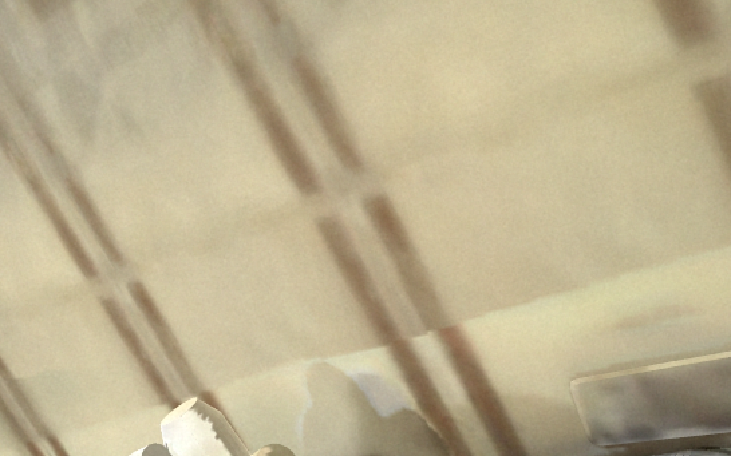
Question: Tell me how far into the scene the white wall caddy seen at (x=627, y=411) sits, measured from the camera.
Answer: Approx. 295 mm.

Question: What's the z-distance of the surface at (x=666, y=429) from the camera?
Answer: Approx. 290 mm.

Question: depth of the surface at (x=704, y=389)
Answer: Approx. 276 mm.

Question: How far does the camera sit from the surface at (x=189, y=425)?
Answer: Approx. 308 mm.

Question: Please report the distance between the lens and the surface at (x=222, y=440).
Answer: Approx. 311 mm.

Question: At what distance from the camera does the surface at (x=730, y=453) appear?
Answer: Approx. 282 mm.

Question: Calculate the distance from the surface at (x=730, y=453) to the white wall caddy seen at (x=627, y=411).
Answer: Approx. 35 mm.

